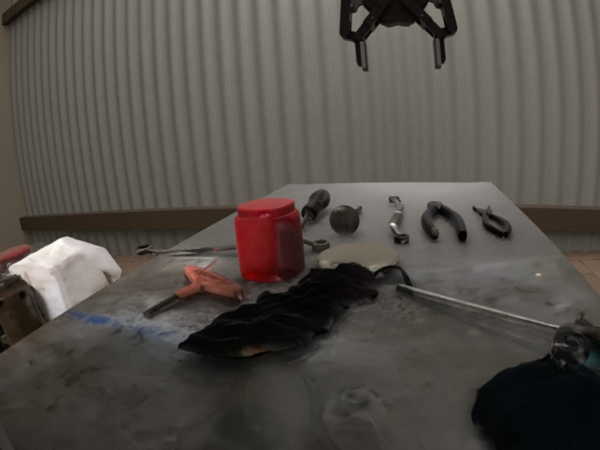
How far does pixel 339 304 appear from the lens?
269 millimetres

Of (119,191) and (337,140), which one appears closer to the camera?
(337,140)

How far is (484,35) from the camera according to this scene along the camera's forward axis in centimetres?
92.8

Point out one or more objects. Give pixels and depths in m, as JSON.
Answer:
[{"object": "long thin steel rod", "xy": [497, 315], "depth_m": 0.221}, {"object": "rusty metal cylinder", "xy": [16, 321], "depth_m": 0.652}, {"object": "red can", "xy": [262, 227], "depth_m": 0.325}, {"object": "black cloth rag", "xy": [240, 328], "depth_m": 0.229}]

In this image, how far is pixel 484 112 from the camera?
1.009 metres

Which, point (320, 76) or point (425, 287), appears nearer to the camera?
point (425, 287)

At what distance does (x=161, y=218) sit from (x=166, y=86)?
53.7cm

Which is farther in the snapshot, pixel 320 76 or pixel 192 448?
pixel 320 76

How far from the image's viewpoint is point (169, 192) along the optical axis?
1.420m

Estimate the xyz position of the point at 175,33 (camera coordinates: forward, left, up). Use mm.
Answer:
(1227, 492, 752)

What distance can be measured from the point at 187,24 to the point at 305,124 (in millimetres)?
626

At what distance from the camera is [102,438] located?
6.03 inches

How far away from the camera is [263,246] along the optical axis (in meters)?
0.329

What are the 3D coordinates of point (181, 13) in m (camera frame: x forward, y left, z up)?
(1.202, 0.470, 0.826)

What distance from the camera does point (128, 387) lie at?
0.647 ft

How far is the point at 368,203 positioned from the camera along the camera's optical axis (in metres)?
0.635

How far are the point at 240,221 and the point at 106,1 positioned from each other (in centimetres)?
161.1

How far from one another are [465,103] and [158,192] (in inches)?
47.82
